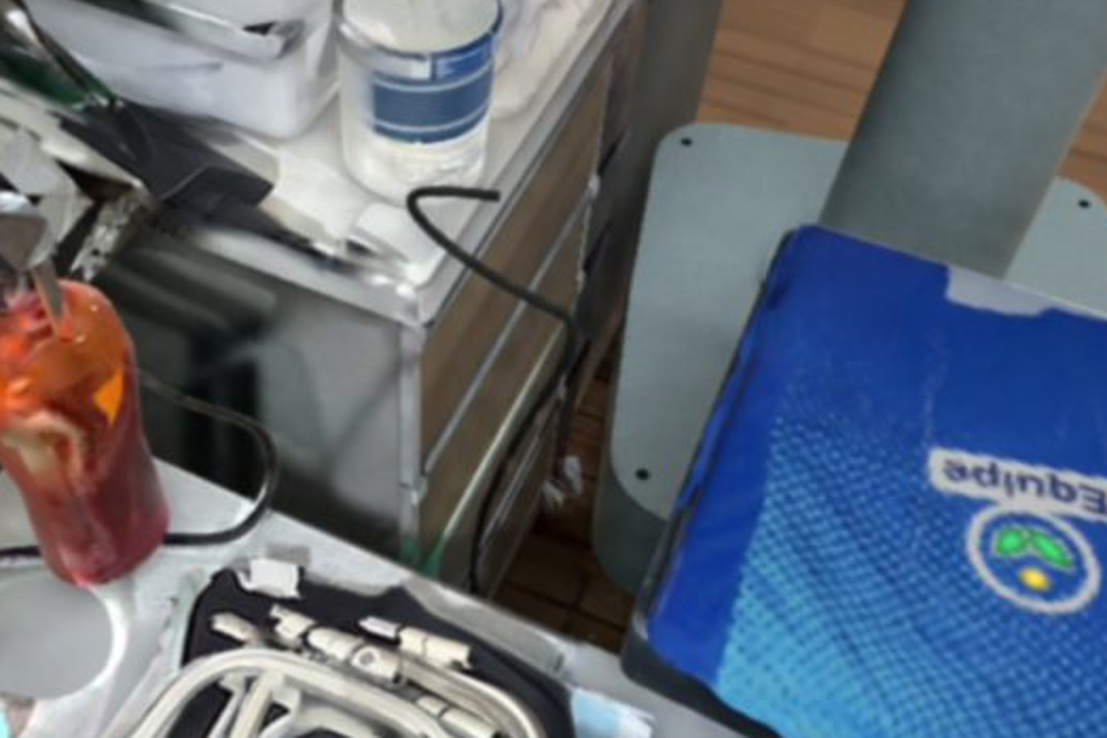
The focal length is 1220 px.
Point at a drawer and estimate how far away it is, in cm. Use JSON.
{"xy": [413, 508], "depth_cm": 89.7}
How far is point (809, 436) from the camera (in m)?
0.608
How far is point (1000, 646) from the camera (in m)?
0.539
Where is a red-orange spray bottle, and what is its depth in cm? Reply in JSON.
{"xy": [113, 504], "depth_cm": 60.0}
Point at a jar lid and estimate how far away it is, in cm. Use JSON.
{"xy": [460, 28], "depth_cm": 65.1}
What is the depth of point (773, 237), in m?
1.283
